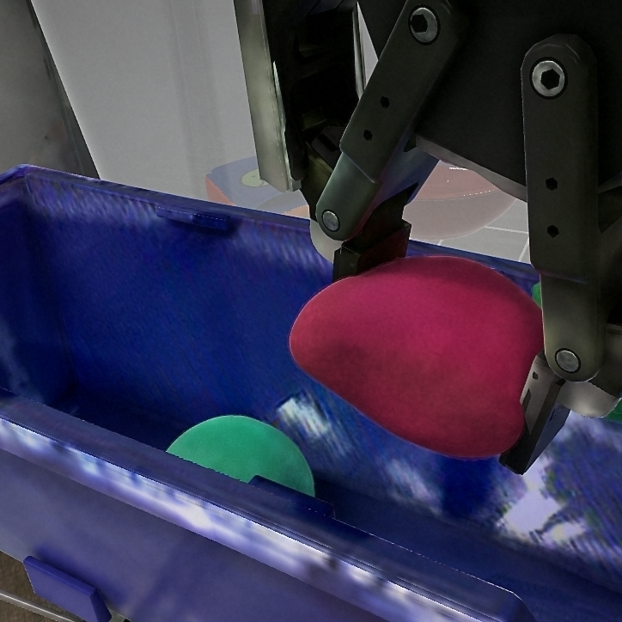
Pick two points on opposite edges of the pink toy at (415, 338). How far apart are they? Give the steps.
Physical size ≈ 4.7 cm
Endpoints: (393, 435), (436, 253)
Apparent size = √((436 − 393)² + (435 − 253)²) = 187 px
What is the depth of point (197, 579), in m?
0.241
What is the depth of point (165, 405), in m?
0.406
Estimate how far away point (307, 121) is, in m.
0.198
